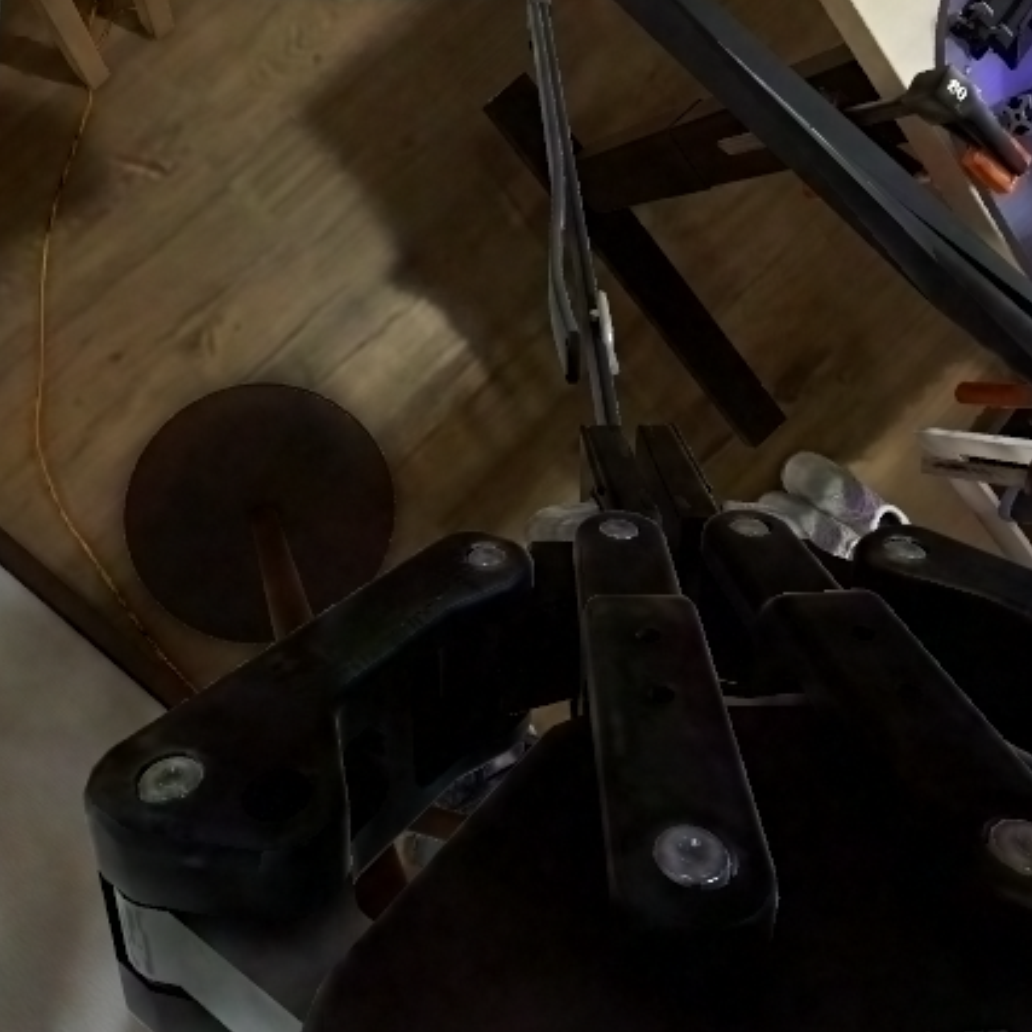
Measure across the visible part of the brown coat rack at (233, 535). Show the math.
Physical size ≈ 39.2 cm
Edges: (140, 581), (369, 435)
Size in the image = √((369 - 140)² + (581 - 435)²) = 272 px
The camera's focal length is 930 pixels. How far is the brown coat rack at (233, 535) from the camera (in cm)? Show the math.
Depth = focal length × physical size / size in the image = 930 × 39.2 / 272 = 134.0 cm
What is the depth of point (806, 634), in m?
0.095
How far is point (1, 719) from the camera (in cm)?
92.0
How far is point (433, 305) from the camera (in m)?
1.452
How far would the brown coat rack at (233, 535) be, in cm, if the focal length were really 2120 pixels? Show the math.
Depth = focal length × physical size / size in the image = 2120 × 39.2 / 272 = 305.5 cm
